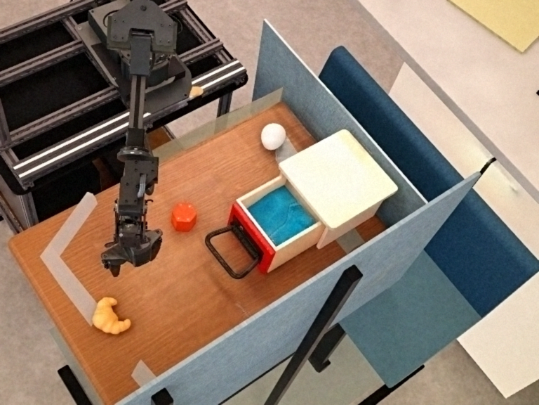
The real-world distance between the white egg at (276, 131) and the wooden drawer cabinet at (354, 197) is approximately 0.2 meters.
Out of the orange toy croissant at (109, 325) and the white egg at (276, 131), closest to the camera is the orange toy croissant.
